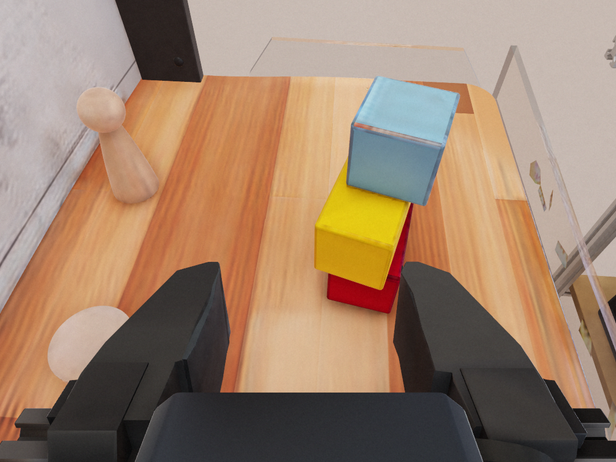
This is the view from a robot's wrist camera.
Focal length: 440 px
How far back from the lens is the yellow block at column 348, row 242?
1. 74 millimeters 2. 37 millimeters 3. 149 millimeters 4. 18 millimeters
3. 149 millimeters
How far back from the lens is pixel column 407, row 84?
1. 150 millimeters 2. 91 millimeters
1. 150 millimeters
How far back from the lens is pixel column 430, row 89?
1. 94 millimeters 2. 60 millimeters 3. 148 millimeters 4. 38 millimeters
3. 148 millimeters
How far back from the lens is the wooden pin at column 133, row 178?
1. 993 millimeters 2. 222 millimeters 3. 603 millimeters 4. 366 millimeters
2. 222 millimeters
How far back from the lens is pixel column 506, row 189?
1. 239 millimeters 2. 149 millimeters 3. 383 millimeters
1. 239 millimeters
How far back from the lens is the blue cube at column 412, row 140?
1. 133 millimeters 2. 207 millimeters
1. 133 millimeters
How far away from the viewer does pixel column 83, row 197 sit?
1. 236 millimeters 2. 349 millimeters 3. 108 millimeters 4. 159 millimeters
1. 236 millimeters
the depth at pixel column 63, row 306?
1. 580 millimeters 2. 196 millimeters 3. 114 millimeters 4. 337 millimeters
2. 196 millimeters
